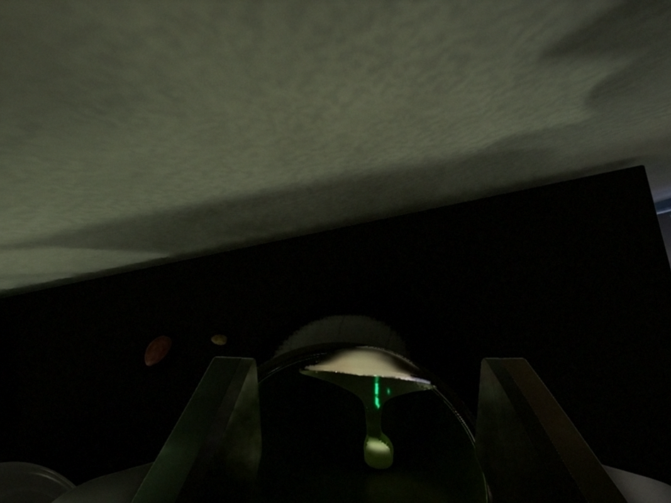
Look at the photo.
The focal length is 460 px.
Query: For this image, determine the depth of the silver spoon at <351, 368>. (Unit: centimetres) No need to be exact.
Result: Depth: 9 cm.
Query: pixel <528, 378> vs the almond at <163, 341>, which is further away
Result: Looks like the almond at <163, 341>.
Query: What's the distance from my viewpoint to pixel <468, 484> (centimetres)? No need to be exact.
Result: Its depth is about 18 cm.
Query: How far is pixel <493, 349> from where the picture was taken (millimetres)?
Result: 230 mm or so.
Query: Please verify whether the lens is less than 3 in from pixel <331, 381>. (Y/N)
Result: N
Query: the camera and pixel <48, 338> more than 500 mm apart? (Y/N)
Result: N
